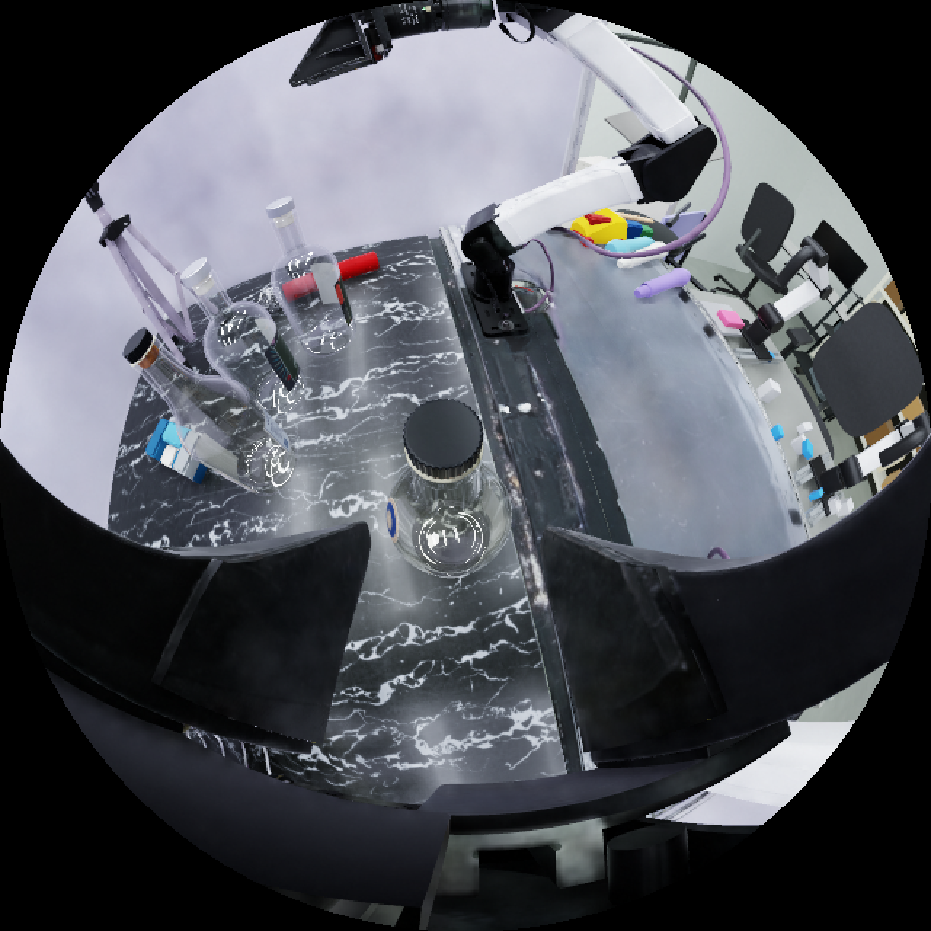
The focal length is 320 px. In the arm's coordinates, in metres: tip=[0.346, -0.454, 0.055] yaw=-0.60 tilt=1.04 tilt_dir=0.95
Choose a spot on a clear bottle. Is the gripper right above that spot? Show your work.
Clear bottle: at (440, 528)
Where the gripper would land: (453, 549)
Gap right in the picture ≈ -0.008 m
Gap up in the picture ≈ 0.009 m
Picture right, in the arm's axes = (cos(yaw), sin(yaw)) = (cos(-0.60), sin(-0.60)) = (0.825, -0.565)
Picture up, in the arm's axes = (-sin(yaw), cos(yaw)) = (0.565, 0.825)
Move = gap right × picture right + gap up × picture up = -0.008 × (0.825, -0.565) + 0.009 × (0.565, 0.825) = (-0.002, 0.012) m
Target = tip + move = (0.346, -0.454) + (-0.002, 0.012) = (0.344, -0.442) m
Length of the move = √((-0.002)² + 0.012²) = 0.012 m
Lined up (within 0.02 m)? 0.012 < 0.02, so yes
